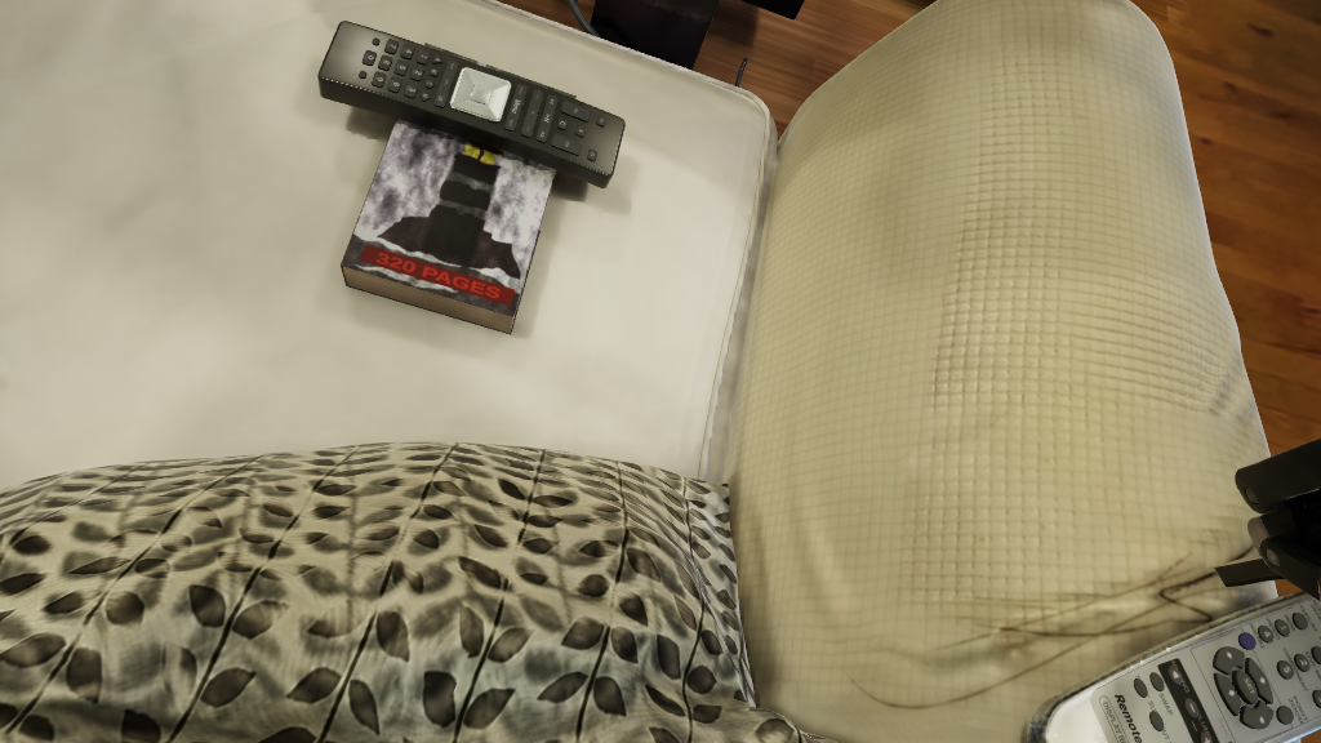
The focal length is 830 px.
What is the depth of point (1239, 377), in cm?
43.0
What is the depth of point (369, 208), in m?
0.503
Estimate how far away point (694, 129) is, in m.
0.637
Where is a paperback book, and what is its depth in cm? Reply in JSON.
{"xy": [409, 239], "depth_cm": 50.3}
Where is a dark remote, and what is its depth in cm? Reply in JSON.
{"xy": [401, 65], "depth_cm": 51.1}
